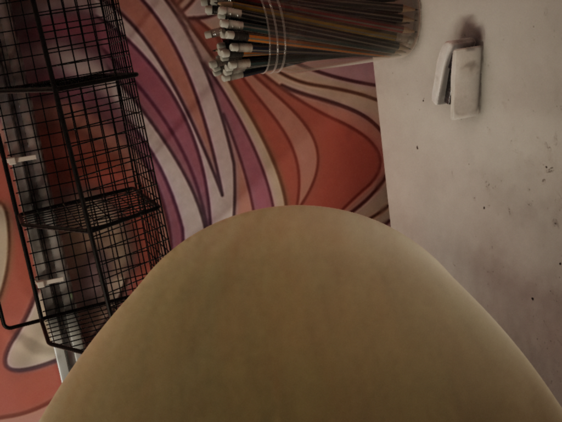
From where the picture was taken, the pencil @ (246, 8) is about 22.0 inches away.
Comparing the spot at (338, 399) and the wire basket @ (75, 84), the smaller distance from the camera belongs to the spot at (338, 399).
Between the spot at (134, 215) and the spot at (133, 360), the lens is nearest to the spot at (133, 360).
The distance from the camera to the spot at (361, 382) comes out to 2.3 inches.
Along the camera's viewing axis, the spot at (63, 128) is 20.4 inches out.
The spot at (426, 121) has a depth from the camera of 24.8 inches.
